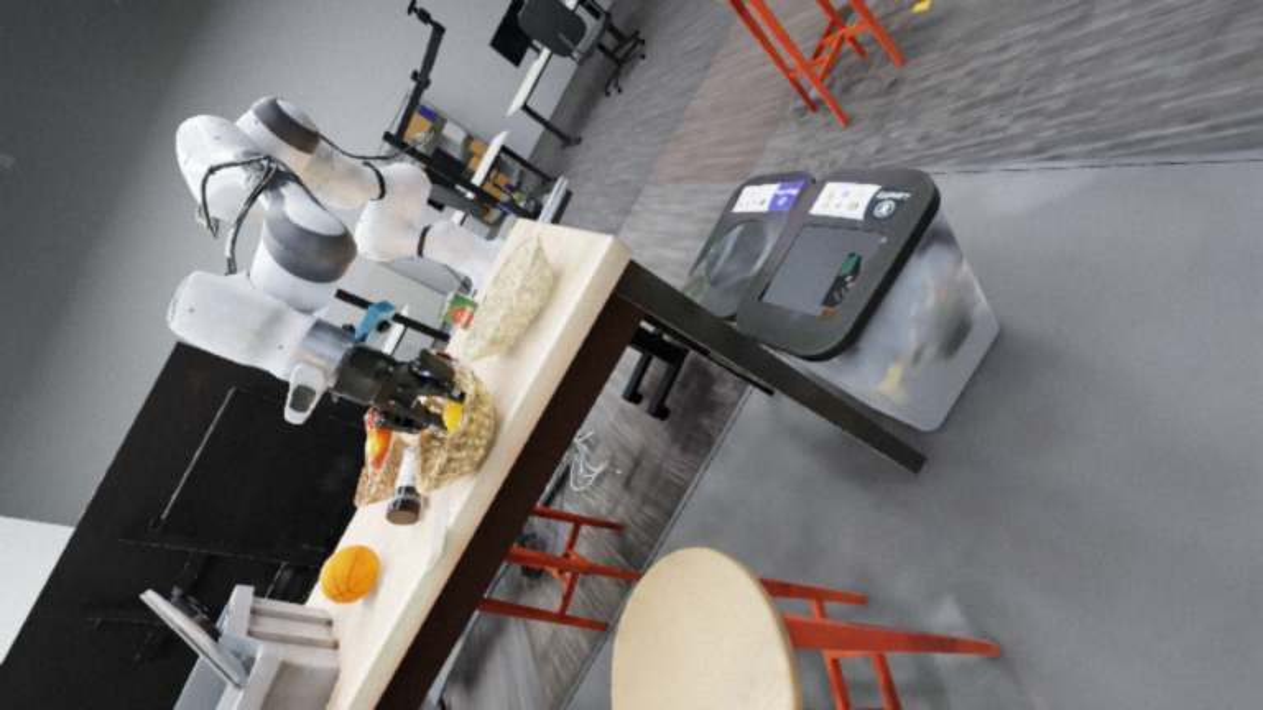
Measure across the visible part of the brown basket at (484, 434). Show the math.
Actual span: about 16.0 cm
Opposite edges: (423, 496), (483, 383)
Span in the image = sqrt((483 - 423)^2 + (496 - 383)^2) = 128 px
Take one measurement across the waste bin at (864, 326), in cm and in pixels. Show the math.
Actual span: about 39.1 cm
Opposite edges: (830, 381), (940, 197)
Span in the image = sqrt((940 - 830)^2 + (381 - 197)^2) = 214 px
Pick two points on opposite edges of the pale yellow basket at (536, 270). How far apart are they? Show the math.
Actual span: about 19.7 cm
Opposite edges: (471, 361), (544, 251)
Span in the image = sqrt((544 - 471)^2 + (361 - 251)^2) = 132 px
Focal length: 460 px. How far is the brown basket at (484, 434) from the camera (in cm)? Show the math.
Depth = focal length * actual span / span in the image = 460 * 16.0 / 128 = 57.5 cm
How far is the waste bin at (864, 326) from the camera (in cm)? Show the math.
Depth = focal length * actual span / span in the image = 460 * 39.1 / 214 = 84.0 cm
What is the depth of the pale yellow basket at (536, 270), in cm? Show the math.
Depth = focal length * actual span / span in the image = 460 * 19.7 / 132 = 68.7 cm
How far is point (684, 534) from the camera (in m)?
1.630
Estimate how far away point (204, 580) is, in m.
1.771
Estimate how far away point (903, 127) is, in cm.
160.4
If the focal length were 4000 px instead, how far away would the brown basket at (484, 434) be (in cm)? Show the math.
Depth = focal length * actual span / span in the image = 4000 * 16.0 / 128 = 500.0 cm
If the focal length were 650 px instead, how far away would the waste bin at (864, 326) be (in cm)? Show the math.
Depth = focal length * actual span / span in the image = 650 * 39.1 / 214 = 118.8 cm
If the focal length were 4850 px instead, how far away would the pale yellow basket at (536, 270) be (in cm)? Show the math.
Depth = focal length * actual span / span in the image = 4850 * 19.7 / 132 = 723.8 cm
